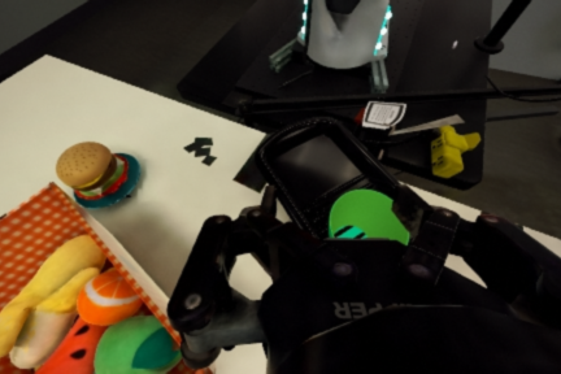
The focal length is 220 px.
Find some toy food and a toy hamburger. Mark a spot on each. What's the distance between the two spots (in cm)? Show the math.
Toy food: at (108, 169), depth ≈ 31.1 cm
Toy hamburger: at (85, 155), depth ≈ 29.2 cm
Gap in the image plane ≈ 2.3 cm
Depth gap = 31.1 - 29.2 = 1.9 cm
Straight-line distance = √(gap in the image plane² + depth gap²) = √(2.3² + 1.9²) = 3.0 cm
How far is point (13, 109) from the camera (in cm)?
44.4
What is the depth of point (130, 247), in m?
0.301
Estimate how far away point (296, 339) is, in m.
0.062
